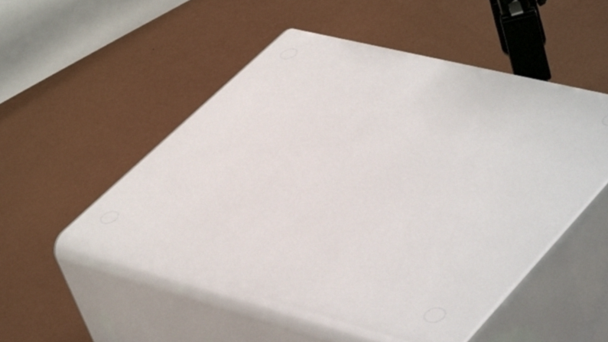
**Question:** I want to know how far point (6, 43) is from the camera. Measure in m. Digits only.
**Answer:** 2.28

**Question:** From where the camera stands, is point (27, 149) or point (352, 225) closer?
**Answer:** point (352, 225)

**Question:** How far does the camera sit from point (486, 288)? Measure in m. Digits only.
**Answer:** 1.19

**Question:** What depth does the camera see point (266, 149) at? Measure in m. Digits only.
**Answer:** 1.38

